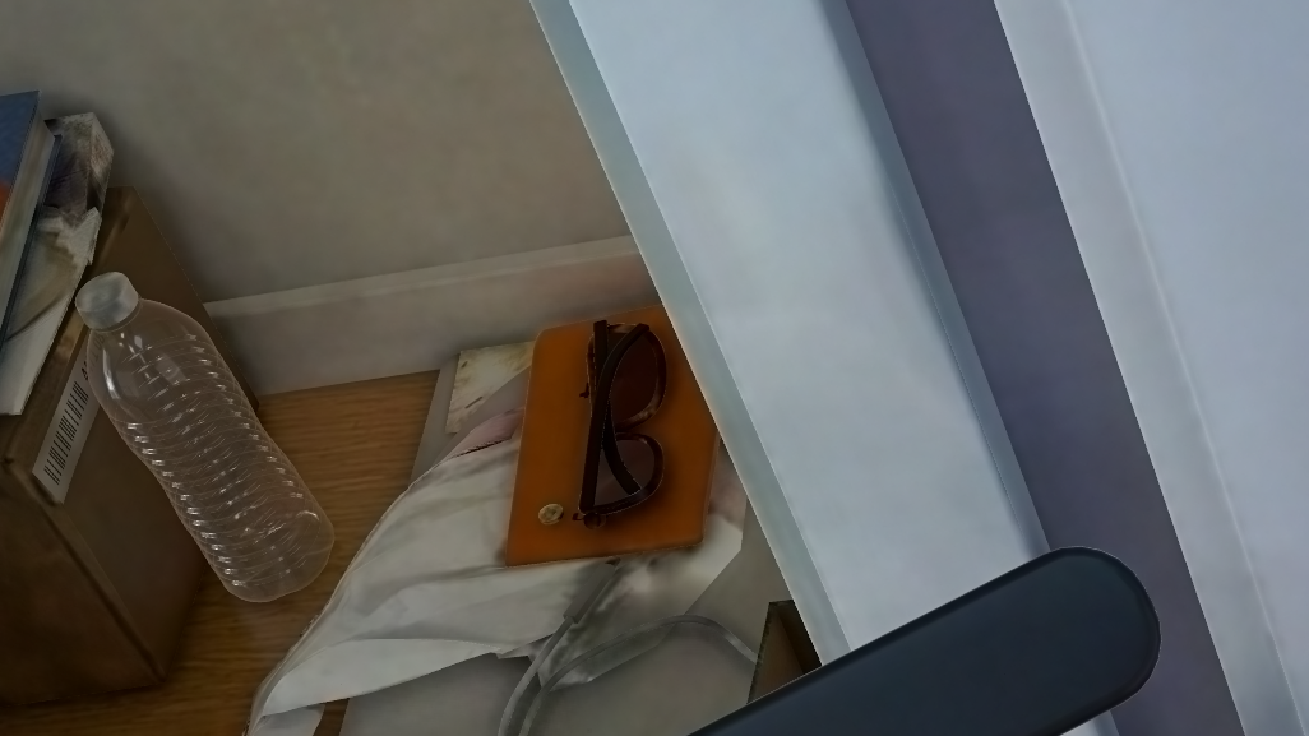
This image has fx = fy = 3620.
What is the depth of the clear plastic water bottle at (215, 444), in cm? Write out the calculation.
Physical size ≈ 5.7 cm
Edges: (158, 482), (257, 417)
Apparent size = √((257 - 158)² + (482 - 417)²) = 118 px
Depth = focal length × physical size / apparent size = 3620 × 5.7 / 118 = 174.9 cm
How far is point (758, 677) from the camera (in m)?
1.46
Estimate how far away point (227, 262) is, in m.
1.87
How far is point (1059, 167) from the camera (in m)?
0.69
